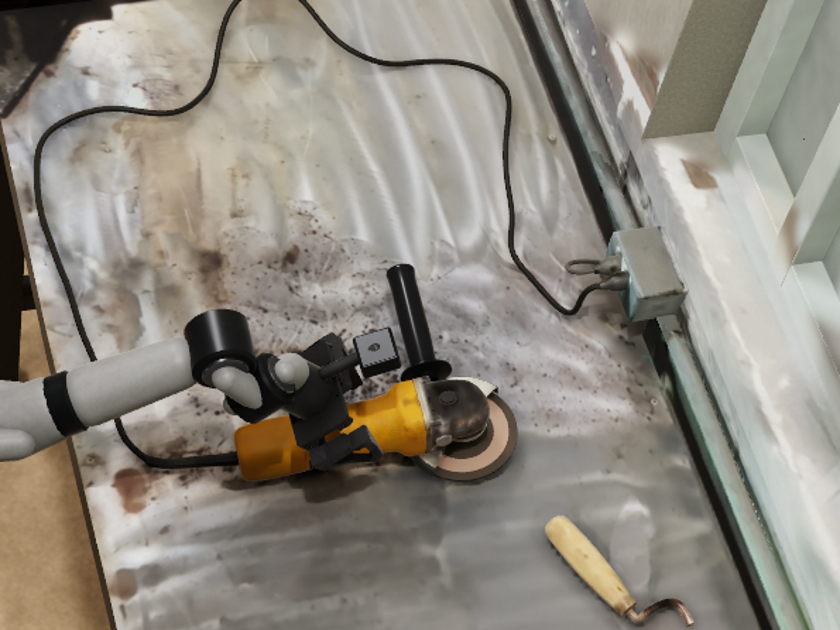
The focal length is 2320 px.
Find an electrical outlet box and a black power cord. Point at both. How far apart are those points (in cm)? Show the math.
Electrical outlet box: pixel (647, 287), depth ~ 267.8 cm
Black power cord: pixel (466, 65), depth ~ 293.9 cm
Difference across the image ~ 36.1 cm
Depth difference = 293.9 - 267.8 = 26.1 cm
Straight-line distance = sqrt(difference across the image**2 + depth difference**2) = sqrt(36.1**2 + 26.1**2) = 44.5 cm
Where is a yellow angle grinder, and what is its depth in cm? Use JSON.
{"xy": [470, 417], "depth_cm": 253.1}
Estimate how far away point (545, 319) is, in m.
2.739
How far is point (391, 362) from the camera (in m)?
2.388
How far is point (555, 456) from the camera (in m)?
2.628
